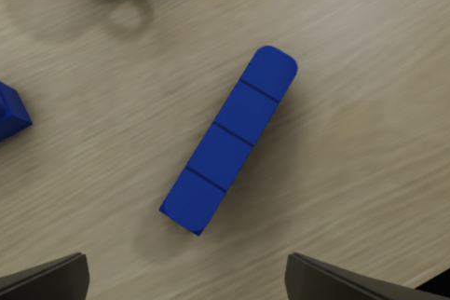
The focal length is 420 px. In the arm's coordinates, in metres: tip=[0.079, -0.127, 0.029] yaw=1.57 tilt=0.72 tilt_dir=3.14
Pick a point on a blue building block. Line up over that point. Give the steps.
Blue building block: at (197, 185)
Going straight down, the gripper lands at: (188, 226)
Gap right in the picture ≈ 0.005 m
Gap up in the picture ≈ 0.023 m
Picture right, in the arm's axes = (cos(yaw), sin(yaw)) = (cos(1.57), sin(1.57)) = (0.001, 1.000)
Picture up, in the arm's axes = (-sin(yaw), cos(yaw)) = (-1.000, 0.001)
Move = gap right * picture right + gap up * picture up = 0.005 * (0.001, 1.000) + 0.023 * (-1.000, 0.001) = (-0.023, 0.005) m
Goal = tip + move = (0.079, -0.127) + (-0.023, 0.005) = (0.056, -0.122) m
Length of the move = sqrt((-0.023)^2 + 0.005^2) = 0.024 m
Already lined up (within 0.02 m)? 0.024 >= 0.02, so no
